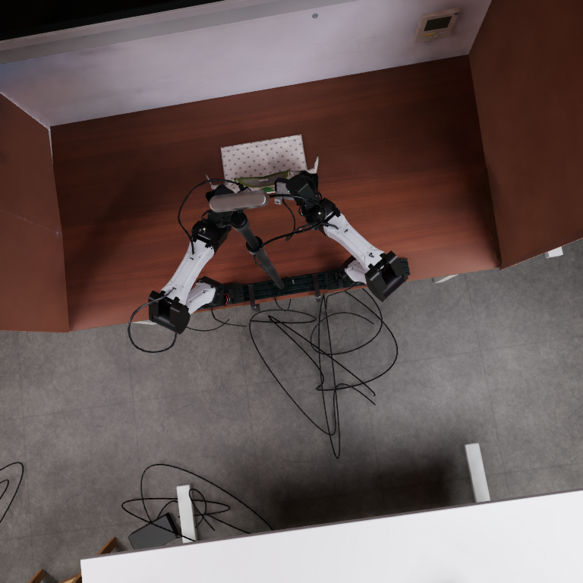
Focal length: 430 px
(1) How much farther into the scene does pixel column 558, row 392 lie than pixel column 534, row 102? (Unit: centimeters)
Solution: roughly 100 cm
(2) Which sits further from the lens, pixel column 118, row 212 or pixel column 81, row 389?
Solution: pixel column 81, row 389
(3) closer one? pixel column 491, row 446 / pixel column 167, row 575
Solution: pixel column 167, row 575
